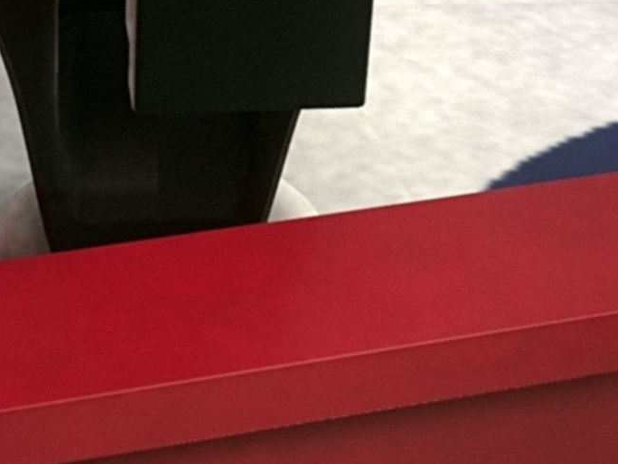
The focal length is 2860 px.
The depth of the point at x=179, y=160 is 0.327 metres.
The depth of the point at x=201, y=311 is 0.279 metres.
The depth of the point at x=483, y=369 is 0.282 metres.
